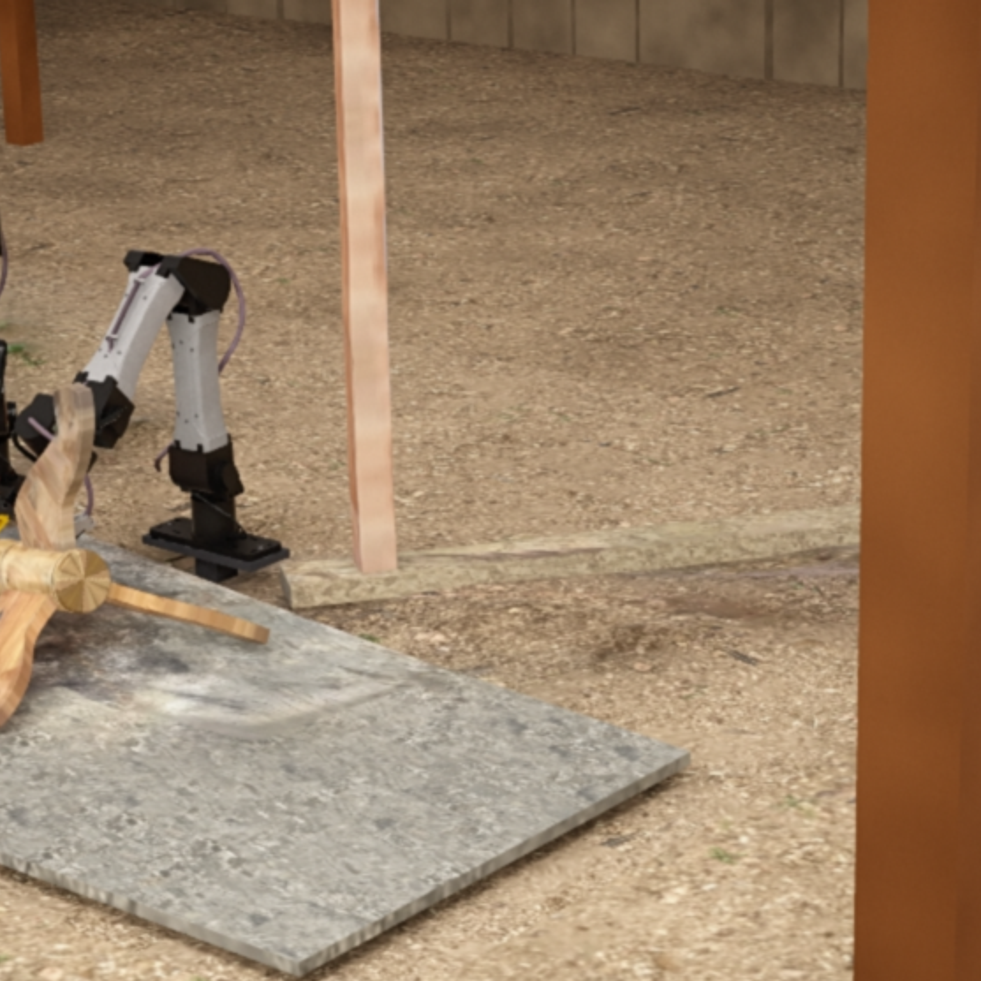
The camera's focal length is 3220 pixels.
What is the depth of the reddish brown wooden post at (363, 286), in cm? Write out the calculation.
Real size ~ 6.0 cm
Opposite edges: (342, 287), (387, 285)
Size in pixels = sqrt((387 - 342)**2 + (287 - 285)**2) = 45 px
Depth = focal length * real size / size in pixels = 3220 * 6.0 / 45 = 429.3 cm
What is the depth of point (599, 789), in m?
3.662
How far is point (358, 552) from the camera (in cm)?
436.0
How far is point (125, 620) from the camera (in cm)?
422.3
